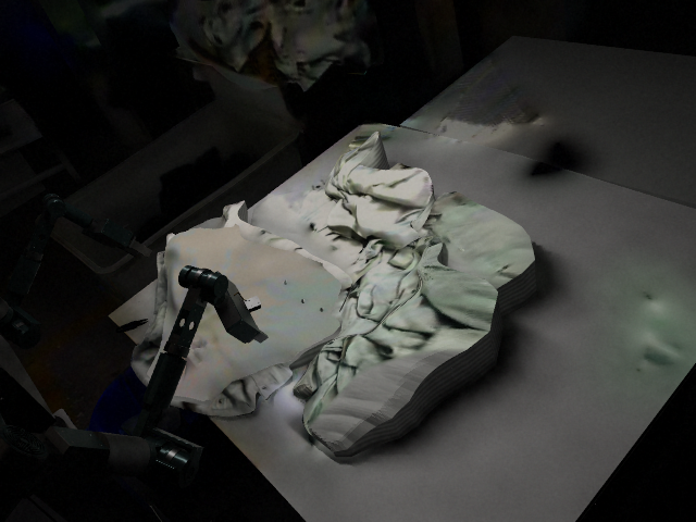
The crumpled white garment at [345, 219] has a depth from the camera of 1.9 m.
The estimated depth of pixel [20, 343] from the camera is 1.6 m.
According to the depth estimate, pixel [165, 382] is 1.1 m from the camera.
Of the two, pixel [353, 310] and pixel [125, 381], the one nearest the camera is pixel [353, 310].
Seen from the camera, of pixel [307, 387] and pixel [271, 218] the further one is pixel [271, 218].
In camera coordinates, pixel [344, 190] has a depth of 2.0 m.
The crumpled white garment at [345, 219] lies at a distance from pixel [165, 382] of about 0.9 m.
